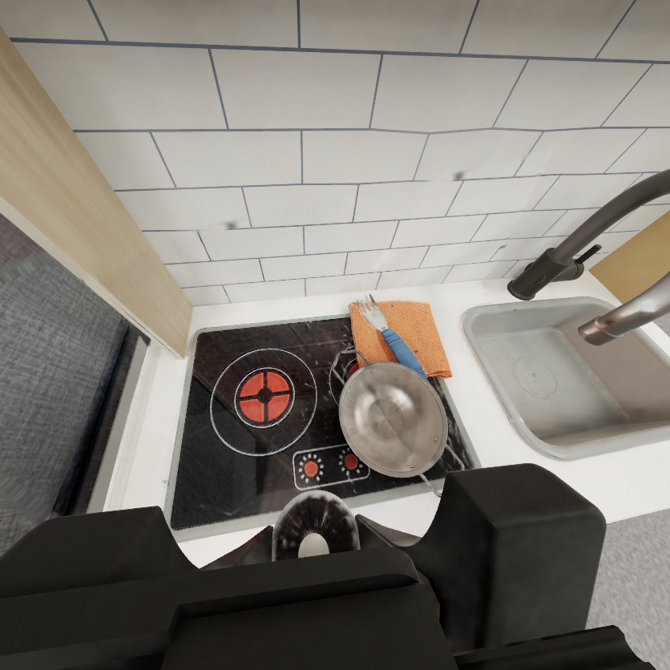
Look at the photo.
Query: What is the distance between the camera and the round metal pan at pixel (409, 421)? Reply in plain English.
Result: That's 24.7 centimeters.
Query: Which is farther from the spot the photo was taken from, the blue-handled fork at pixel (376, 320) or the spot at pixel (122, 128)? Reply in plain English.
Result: The blue-handled fork at pixel (376, 320) sits farther back.
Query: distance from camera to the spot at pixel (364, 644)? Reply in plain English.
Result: 2.7 centimeters or so.
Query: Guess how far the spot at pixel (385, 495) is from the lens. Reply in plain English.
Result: It's roughly 21.6 centimeters from the lens.
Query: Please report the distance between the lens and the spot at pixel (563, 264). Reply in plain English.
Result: 29.6 centimeters.
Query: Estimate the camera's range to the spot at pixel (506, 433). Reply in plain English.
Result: About 25.8 centimeters from the camera.
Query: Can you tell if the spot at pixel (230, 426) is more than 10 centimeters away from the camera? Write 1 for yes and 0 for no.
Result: 1
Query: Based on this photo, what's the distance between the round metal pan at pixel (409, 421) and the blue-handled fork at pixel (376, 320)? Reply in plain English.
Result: Around 11.7 centimeters, point to point.
